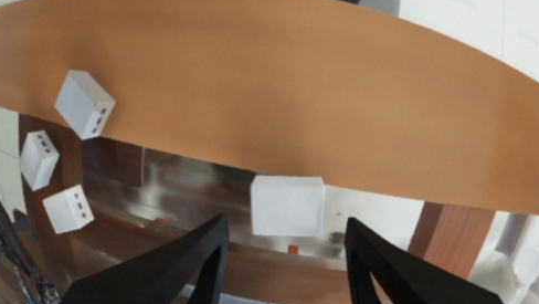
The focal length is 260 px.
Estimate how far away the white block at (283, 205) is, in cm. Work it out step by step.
True size ≈ 3.2 cm
Edges: (250, 205), (323, 207)
Size in the image = √((323 − 250)² + (207 − 205)²) = 73 px
Depth = focal length × true size ÷ size in the image = 260 × 3.2 ÷ 73 = 11.4 cm
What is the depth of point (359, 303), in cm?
8.7
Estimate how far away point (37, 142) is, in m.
0.107
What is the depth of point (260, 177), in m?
0.124
